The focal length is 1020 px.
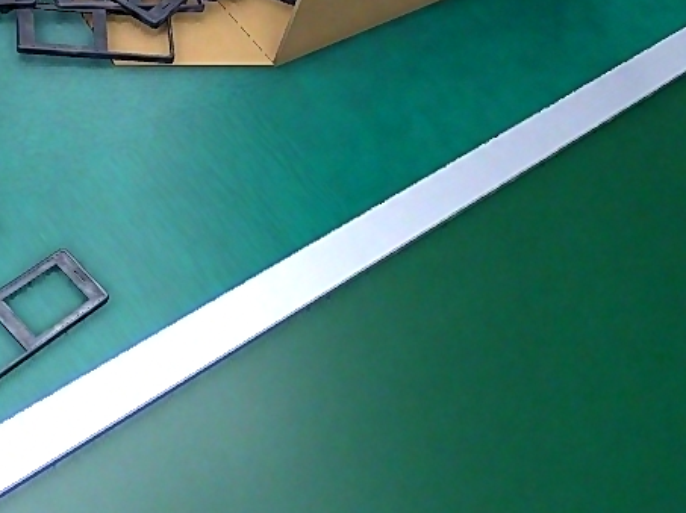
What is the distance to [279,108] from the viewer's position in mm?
854

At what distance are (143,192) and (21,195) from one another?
0.298 ft

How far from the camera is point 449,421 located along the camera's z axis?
75.6 cm

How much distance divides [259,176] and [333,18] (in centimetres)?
16.2

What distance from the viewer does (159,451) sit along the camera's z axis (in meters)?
0.673

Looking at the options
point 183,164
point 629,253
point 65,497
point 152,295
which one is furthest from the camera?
point 629,253

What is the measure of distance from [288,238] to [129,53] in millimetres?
199

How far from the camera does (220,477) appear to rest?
2.222ft

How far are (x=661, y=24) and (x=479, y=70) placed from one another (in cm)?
24.0

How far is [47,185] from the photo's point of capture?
745 millimetres

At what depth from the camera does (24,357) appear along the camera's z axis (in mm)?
665

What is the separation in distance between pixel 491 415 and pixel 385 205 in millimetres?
186

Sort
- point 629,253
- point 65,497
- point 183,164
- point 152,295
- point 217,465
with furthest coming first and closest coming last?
1. point 629,253
2. point 183,164
3. point 152,295
4. point 217,465
5. point 65,497

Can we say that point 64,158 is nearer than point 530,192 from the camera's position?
Yes

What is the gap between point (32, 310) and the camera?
691 mm

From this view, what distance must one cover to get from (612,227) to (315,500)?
0.383 meters

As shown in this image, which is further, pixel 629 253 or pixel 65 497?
pixel 629 253

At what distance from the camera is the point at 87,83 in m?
0.804

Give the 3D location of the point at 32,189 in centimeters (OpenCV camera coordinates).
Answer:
(-23.0, -5.0, 73.9)

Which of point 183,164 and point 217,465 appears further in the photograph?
point 183,164

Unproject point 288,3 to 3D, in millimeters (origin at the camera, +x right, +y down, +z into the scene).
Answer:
(-49, -227, 908)

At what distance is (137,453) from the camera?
0.667 metres

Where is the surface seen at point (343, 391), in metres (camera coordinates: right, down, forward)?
(0.000, 0.098, 0.740)
